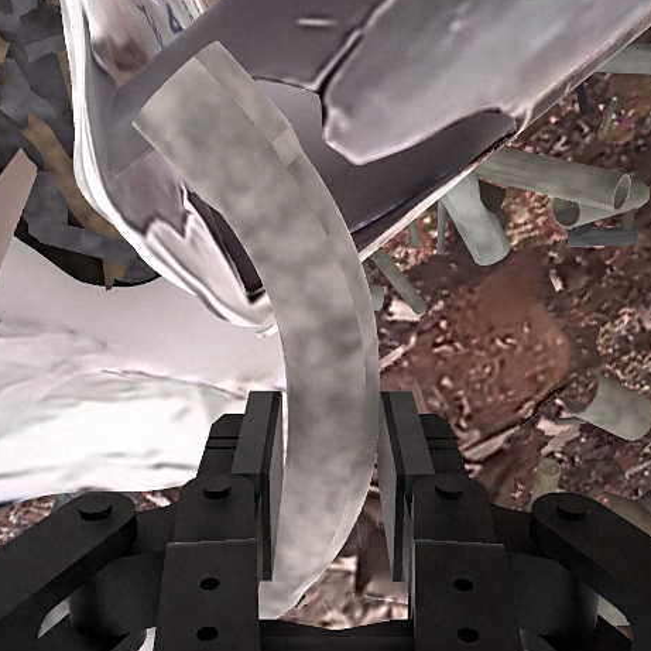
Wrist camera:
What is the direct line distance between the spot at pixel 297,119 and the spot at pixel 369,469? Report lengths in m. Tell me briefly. 0.24 meters
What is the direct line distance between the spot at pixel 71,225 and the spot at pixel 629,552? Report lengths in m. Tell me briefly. 0.48 meters
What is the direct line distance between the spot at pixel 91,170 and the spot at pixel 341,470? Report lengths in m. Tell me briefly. 0.15 meters
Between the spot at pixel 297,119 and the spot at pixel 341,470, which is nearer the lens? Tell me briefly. The spot at pixel 341,470 is nearer.
